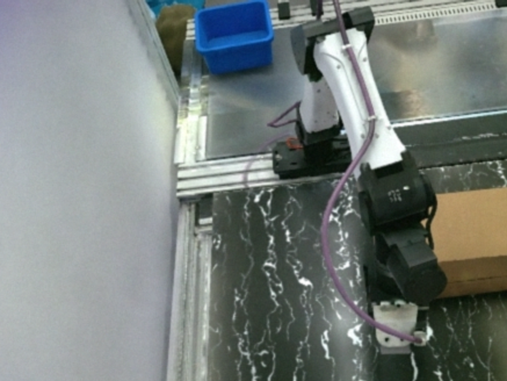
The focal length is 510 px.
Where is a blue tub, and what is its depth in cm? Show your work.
Position in the image: (231, 42)
Edge pixels: (196, 43), (273, 30)
Span in the image = √((273 - 196)² + (43 - 30)²) = 78 px
Physical span ≈ 18.9 cm
Distance from the camera = focal length × physical span / span in the image = 510 × 18.9 / 78 = 123.6 cm
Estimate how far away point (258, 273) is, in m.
0.972
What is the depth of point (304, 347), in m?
0.884
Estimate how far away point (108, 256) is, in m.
0.787
